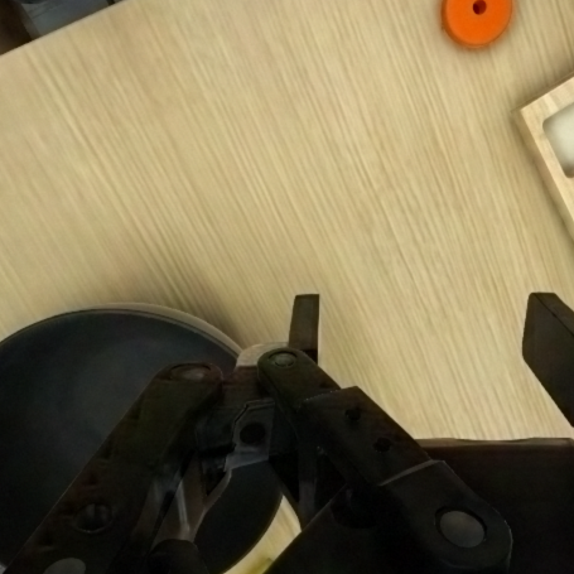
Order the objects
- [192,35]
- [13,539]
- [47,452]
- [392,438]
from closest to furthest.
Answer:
[392,438]
[192,35]
[13,539]
[47,452]

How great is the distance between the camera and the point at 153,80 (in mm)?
302

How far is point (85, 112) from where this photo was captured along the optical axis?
306 mm

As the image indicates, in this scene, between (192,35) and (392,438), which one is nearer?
(392,438)

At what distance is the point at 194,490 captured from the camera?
104 mm

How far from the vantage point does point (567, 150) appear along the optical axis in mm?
313

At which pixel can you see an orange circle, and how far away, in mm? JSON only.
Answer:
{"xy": [467, 20], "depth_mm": 286}

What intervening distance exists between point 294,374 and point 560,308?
0.259 ft

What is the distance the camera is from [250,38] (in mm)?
297

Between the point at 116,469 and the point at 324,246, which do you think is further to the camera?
the point at 324,246

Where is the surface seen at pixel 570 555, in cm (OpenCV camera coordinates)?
(3.8, 3.6, 7.2)

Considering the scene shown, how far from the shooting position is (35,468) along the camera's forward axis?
0.343 metres

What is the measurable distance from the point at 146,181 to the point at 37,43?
0.283 ft

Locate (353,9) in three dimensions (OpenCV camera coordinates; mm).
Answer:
(36, -149, 294)

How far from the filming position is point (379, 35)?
0.977 ft

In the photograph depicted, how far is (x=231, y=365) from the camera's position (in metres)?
0.338

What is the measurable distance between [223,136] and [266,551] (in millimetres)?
279

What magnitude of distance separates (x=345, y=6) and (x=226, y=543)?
1.002ft
